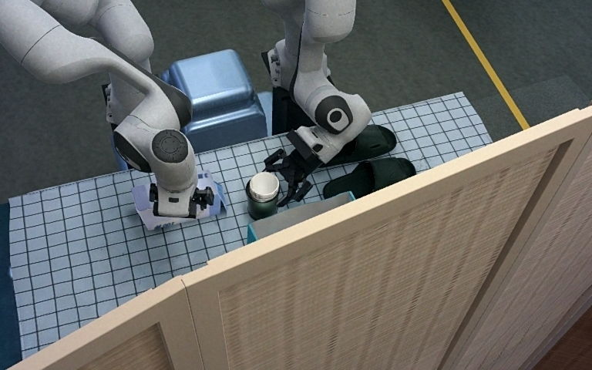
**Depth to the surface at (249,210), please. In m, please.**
1.70

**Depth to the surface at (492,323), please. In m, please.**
1.24

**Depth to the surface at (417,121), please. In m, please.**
1.94

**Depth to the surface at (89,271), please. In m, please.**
1.60

